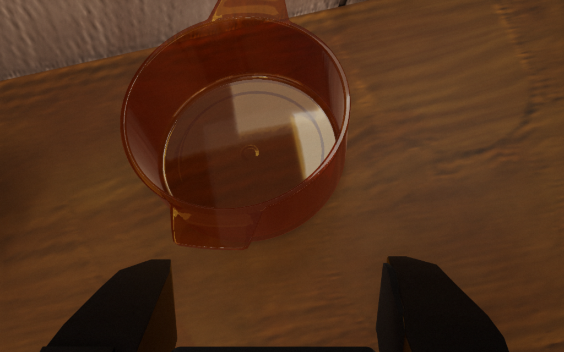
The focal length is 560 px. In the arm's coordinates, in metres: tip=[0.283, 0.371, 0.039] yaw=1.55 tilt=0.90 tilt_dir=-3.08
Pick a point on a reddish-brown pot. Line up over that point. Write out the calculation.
Reddish-brown pot: pixel (236, 174)
Where the gripper would land: (299, 334)
Error right in the picture ~ -0.025 m
Error up in the picture ~ 0.065 m
Picture right, in the arm's axes = (cos(yaw), sin(yaw)) = (cos(1.55), sin(1.55)) = (0.021, 1.000)
Picture up, in the arm's axes = (-sin(yaw), cos(yaw)) = (-1.000, 0.021)
Move = error right * picture right + error up * picture up = -0.025 * (0.021, 1.000) + 0.065 * (-1.000, 0.021) = (-0.066, -0.024) m
Target = tip + move = (0.283, 0.371) + (-0.066, -0.024) = (0.217, 0.347) m
Length of the move = sqrt((-0.066)**2 + (-0.024)**2) = 0.070 m
Lined up before the move (within 0.02 m)? 0.070 >= 0.02, so no
